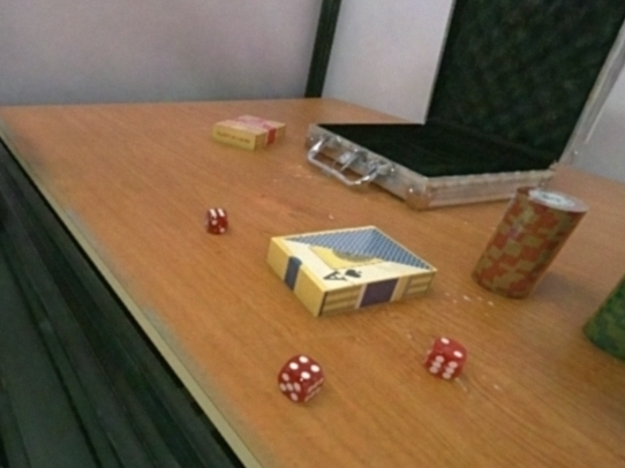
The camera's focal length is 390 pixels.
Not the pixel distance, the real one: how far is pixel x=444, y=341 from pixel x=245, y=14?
It's about 77.4 cm.
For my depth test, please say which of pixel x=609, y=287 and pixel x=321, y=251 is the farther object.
That would be pixel x=609, y=287.
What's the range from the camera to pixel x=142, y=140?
Looks like 47.5 cm.
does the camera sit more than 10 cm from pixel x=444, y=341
yes
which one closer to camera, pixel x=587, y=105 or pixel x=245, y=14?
That's pixel x=587, y=105.
